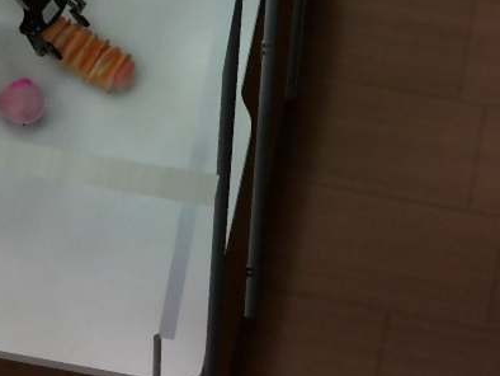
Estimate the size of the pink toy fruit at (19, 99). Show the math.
True span ≈ 6.2 cm
Opposite edges: (6, 86), (38, 118)
Apparent span = √((38 - 6)² + (118 - 86)²) = 45 px
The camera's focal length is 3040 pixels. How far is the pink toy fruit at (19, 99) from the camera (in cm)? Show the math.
Distance from the camera = focal length · true span / apparent span = 3040 · 6.2 / 45 = 418.8 cm
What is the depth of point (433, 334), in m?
4.85
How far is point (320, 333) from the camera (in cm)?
485.4
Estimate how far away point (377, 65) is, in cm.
508.3
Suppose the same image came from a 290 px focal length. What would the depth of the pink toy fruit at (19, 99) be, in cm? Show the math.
Distance from the camera = focal length · true span / apparent span = 290 · 6.2 / 45 = 40.0 cm
